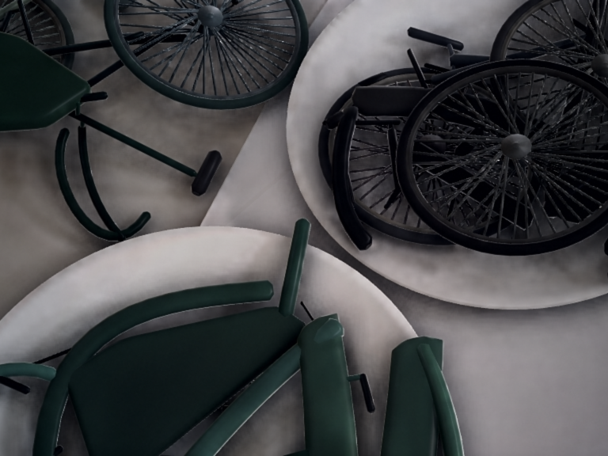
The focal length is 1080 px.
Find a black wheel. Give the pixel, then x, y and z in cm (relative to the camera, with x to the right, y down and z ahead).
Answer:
(516, 155), at (5.8, -2.0, 29.3)

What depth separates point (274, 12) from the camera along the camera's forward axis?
1.179ft

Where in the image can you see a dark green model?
(183, 376)

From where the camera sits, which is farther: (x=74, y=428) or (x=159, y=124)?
(x=159, y=124)

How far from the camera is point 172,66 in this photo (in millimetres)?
362

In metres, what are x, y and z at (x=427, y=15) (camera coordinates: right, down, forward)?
(0.040, -0.069, 0.348)

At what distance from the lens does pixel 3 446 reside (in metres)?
0.287

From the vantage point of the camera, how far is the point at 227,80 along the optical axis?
357mm

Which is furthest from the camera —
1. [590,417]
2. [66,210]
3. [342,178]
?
[66,210]

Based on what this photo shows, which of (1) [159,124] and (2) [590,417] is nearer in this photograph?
(2) [590,417]

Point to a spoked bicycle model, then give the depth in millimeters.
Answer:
(204, 27), 345 millimeters

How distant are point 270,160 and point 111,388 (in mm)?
92

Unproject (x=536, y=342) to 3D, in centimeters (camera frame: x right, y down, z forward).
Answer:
(6.4, 3.1, 29.5)

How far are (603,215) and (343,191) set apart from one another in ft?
0.233

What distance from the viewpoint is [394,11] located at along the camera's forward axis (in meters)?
0.348

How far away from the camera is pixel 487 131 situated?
0.305m

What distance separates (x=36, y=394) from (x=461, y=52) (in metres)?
0.168

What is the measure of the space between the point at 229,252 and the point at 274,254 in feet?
0.042

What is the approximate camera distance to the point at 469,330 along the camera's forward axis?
0.980ft

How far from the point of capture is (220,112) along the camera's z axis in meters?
0.350
